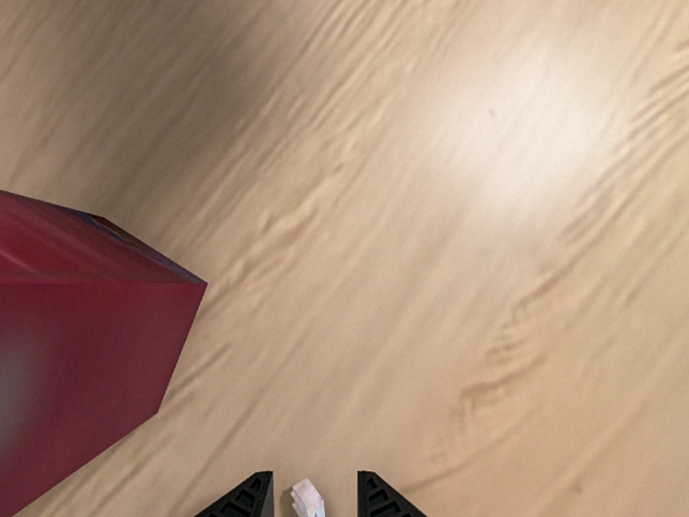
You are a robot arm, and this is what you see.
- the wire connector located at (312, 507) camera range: 12.4 cm
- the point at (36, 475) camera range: 8.2 cm
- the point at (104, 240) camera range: 11.1 cm
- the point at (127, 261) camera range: 10.6 cm
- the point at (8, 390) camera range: 6.5 cm
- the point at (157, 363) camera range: 12.1 cm
